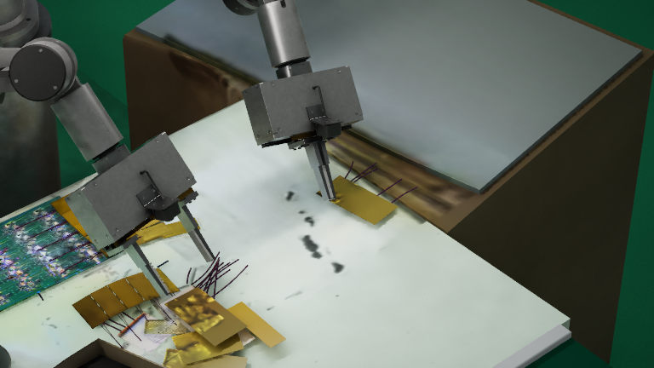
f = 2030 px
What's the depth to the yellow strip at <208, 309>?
Seen from the camera, the yellow strip at <208, 309> lies at a depth of 8.1 ft.
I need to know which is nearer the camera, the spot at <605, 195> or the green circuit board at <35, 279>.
For the spot at <605, 195> versus the green circuit board at <35, 279>, closer to the camera is the green circuit board at <35, 279>.
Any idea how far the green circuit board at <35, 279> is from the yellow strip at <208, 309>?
Going straight from the green circuit board at <35, 279> to the yellow strip at <208, 309> covers 0.7 ft.
